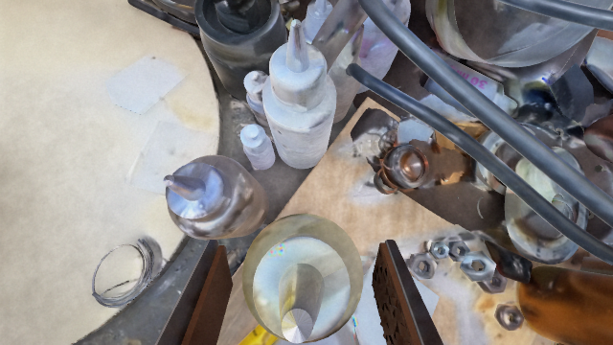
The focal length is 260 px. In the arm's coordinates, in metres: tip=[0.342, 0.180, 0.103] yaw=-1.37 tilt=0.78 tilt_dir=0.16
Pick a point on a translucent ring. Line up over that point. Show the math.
Translucent ring: at (573, 34)
Going straight down, the gripper lands at: (298, 251)
Error right in the picture ≈ 0.189 m
Error up in the picture ≈ 0.146 m
Picture right, in the arm's axes = (cos(yaw), sin(yaw)) = (cos(-1.37), sin(-1.37)) = (0.199, -0.980)
Picture up, in the arm's axes = (-sin(yaw), cos(yaw)) = (0.980, 0.199)
Move = error right × picture right + error up × picture up = 0.189 × (0.199, -0.980) + 0.146 × (0.980, 0.199) = (0.181, -0.156) m
Target = tip + move = (0.342, 0.180) + (0.181, -0.156) = (0.523, 0.024) m
Distance to move = √(0.181² + (-0.156)²) = 0.239 m
Lined up before the move (within 0.02 m)? 0.239 ≥ 0.02, so no
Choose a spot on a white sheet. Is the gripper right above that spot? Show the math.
White sheet: at (143, 84)
Going straight down, the gripper lands at: (298, 251)
Error right in the picture ≈ -0.144 m
Error up in the picture ≈ 0.147 m
Picture right, in the arm's axes = (cos(yaw), sin(yaw)) = (cos(-1.37), sin(-1.37)) = (0.199, -0.980)
Picture up, in the arm's axes = (-sin(yaw), cos(yaw)) = (0.980, 0.199)
Move = error right × picture right + error up × picture up = -0.144 × (0.199, -0.980) + 0.147 × (0.980, 0.199) = (0.115, 0.170) m
Target = tip + move = (0.342, 0.180) + (0.115, 0.170) = (0.457, 0.350) m
Distance to move = √(0.115² + 0.170²) = 0.205 m
Lined up (within 0.02 m)? 0.205 ≥ 0.02, so no
